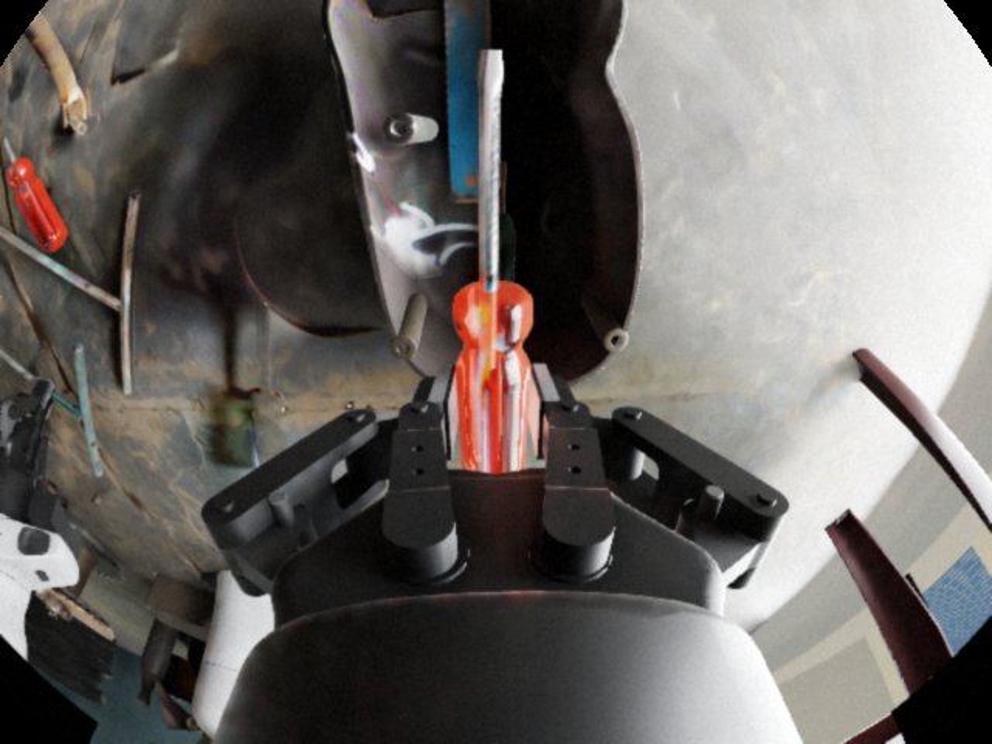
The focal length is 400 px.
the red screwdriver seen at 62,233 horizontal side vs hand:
Left.
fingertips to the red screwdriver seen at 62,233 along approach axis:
60 millimeters.
